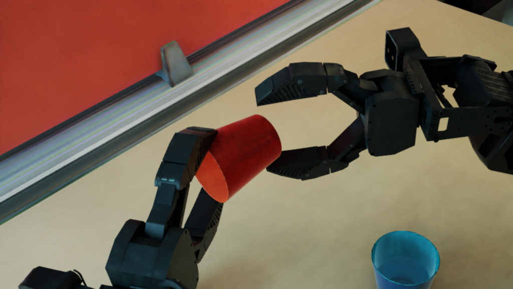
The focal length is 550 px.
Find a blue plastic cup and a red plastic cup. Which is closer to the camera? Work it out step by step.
Blue plastic cup: at (415, 262), depth ≈ 67.2 cm
Red plastic cup: at (226, 175), depth ≈ 54.3 cm
Comparison: 54.3 < 67.2
Closer: red plastic cup
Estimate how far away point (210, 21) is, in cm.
101.7
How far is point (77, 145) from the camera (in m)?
0.909
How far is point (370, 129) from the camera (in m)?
0.588
